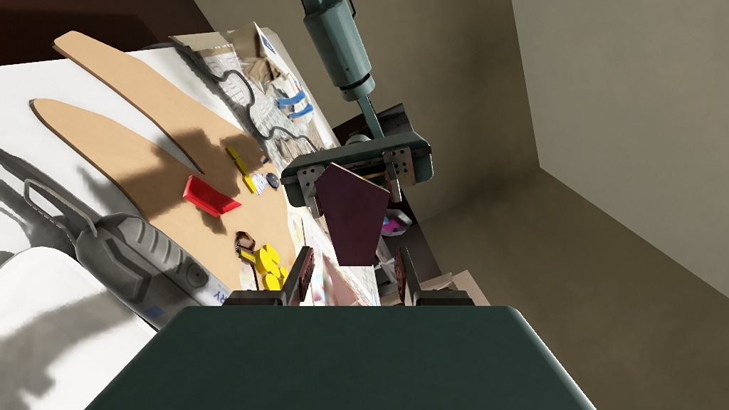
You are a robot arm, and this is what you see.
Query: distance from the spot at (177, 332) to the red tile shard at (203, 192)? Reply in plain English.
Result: They're about 23 centimeters apart.
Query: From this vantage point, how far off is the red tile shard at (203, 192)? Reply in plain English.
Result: Roughly 31 centimeters from the viewpoint.
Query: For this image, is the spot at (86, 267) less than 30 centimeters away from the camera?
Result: Yes
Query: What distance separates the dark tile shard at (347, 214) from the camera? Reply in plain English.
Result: Depth: 23 centimeters.
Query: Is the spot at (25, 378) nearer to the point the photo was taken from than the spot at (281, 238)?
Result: Yes
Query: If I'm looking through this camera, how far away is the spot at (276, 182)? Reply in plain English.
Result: That's 49 centimeters.
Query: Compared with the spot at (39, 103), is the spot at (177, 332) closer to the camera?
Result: Yes
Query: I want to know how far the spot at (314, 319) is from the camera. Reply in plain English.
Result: 12 centimeters or so.
